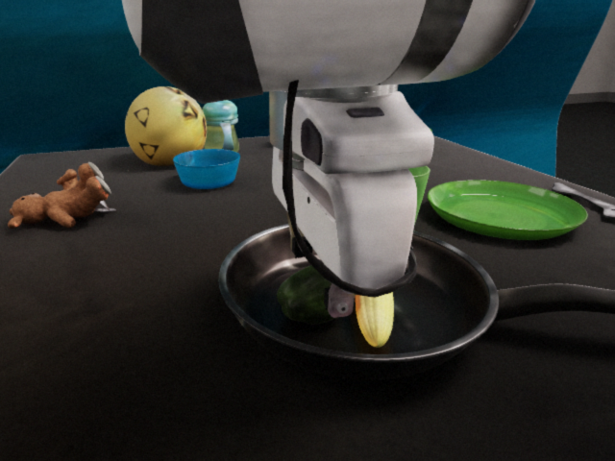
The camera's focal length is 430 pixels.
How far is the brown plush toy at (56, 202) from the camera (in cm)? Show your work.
Real size ≈ 14.2 cm
Edge pixels: (8, 221), (106, 184)
Apparent size = √((106 − 8)² + (221 − 184)²) = 105 px
Depth = focal length × real size ÷ apparent size = 430 × 14.2 ÷ 105 = 58.2 cm
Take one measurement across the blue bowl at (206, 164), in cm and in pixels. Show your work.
Real size ≈ 10.2 cm
Edge pixels: (176, 169), (237, 169)
Apparent size = 237 − 176 = 61 px
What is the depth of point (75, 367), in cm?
34.9
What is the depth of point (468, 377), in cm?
32.5
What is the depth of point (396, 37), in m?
0.172
